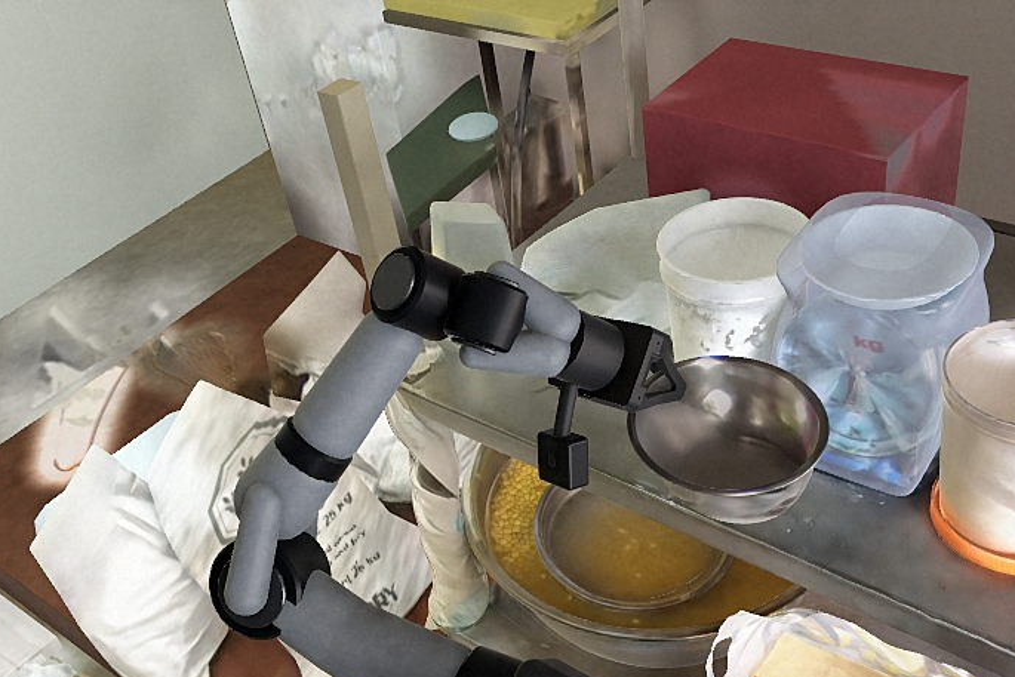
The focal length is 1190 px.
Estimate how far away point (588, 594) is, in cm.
145.1
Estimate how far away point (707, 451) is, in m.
1.047
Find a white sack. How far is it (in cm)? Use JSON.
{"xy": [122, 594], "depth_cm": 234.6}
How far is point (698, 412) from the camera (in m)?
1.040
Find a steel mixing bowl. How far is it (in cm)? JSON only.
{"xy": [720, 430], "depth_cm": 104.4}
